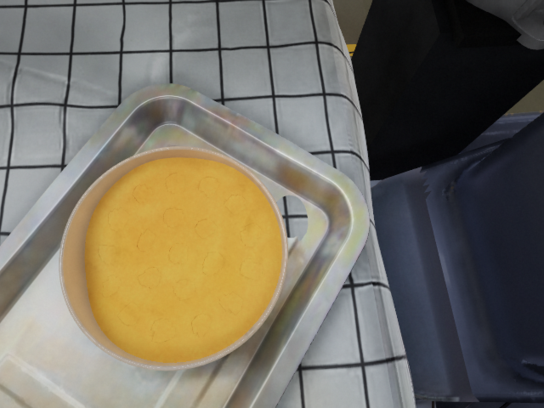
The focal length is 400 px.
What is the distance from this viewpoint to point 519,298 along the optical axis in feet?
1.123

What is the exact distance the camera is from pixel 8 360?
229 mm

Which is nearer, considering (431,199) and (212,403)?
(212,403)

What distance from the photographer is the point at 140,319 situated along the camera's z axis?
19.9 cm

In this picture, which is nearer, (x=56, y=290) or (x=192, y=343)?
(x=192, y=343)

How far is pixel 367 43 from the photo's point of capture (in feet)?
1.628

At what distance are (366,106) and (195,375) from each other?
398 mm

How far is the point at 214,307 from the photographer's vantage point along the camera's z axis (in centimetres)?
20.1

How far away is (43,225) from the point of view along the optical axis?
0.791ft

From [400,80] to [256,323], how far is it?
311mm

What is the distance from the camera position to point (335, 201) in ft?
0.855

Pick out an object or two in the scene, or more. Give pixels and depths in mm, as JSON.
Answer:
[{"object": "bowl", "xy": [74, 296], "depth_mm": 196}]

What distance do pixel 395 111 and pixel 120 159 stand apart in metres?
0.301

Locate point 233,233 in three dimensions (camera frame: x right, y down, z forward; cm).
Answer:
(-2.1, 1.6, 21.3)

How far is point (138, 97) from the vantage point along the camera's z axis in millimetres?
270

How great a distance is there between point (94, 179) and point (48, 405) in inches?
5.31

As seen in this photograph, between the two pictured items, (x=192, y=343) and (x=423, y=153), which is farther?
(x=423, y=153)

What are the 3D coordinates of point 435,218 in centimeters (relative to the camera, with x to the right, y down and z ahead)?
(18.0, 1.6, 44.5)
